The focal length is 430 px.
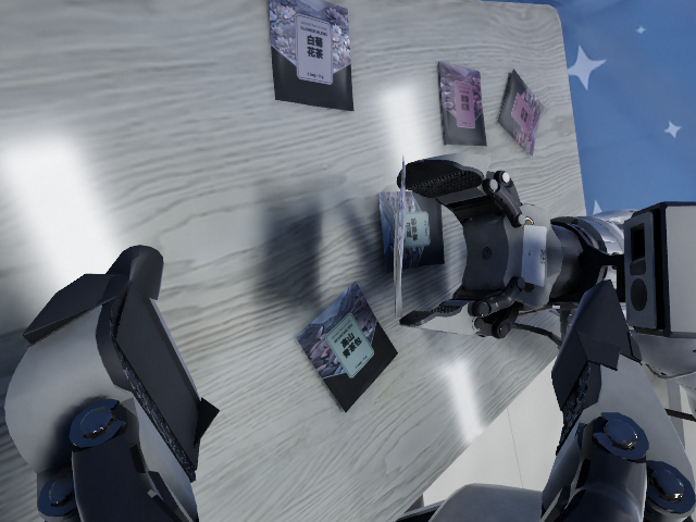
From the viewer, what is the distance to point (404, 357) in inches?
17.53

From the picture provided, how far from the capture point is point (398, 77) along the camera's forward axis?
0.435m

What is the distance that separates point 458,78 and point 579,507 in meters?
0.497

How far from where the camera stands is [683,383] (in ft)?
1.521

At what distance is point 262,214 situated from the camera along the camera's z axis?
0.343 metres

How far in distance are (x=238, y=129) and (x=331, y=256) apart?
12.9cm

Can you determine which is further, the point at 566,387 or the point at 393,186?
the point at 393,186

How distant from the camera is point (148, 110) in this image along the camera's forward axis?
291 millimetres

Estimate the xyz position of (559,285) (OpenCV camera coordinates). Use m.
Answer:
(0.152, 0.017, 0.307)

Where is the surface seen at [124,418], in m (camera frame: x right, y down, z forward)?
(-0.039, 0.027, 0.076)

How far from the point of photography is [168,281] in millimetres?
300

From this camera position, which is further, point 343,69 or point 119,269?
point 343,69

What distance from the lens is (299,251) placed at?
1.198 ft

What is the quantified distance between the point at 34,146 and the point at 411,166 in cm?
22.0

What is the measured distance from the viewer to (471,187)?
0.272 metres

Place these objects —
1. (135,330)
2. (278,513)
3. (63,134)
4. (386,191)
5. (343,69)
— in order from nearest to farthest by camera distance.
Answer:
(135,330), (63,134), (278,513), (343,69), (386,191)

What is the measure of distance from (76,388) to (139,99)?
25.9 centimetres

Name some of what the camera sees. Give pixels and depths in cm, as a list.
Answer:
- green label black packet [342, 335]: 38.7 cm
- pink label black packet [462, 82]: 49.1 cm
